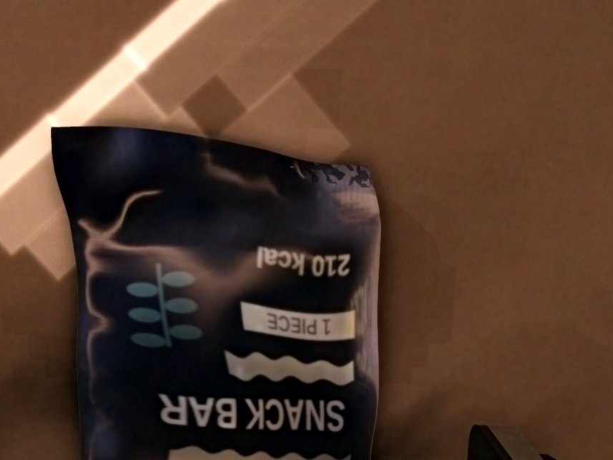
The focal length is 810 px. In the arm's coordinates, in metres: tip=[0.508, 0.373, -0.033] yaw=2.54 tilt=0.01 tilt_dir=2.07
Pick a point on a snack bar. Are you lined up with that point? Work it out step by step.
Snack bar: at (172, 346)
Where the gripper would land: (231, 420)
Gap right in the image ≈ -0.012 m
Gap up in the image ≈ 0.016 m
Image right, in the arm's axes = (cos(yaw), sin(yaw)) = (cos(2.54), sin(2.54)) = (-0.824, 0.566)
Image up, in the arm's axes = (-sin(yaw), cos(yaw)) = (-0.566, -0.824)
Move = gap right × image right + gap up × image up = -0.012 × (-0.824, 0.566) + 0.016 × (-0.566, -0.824) = (0.001, -0.020) m
Target = tip + move = (0.508, 0.373) + (0.001, -0.020) = (0.509, 0.353) m
Length of the move = √(0.001² + (-0.020)²) = 0.02002 m
Lined up (within 0.02 m)? 0.02002 ≥ 0.02, so no
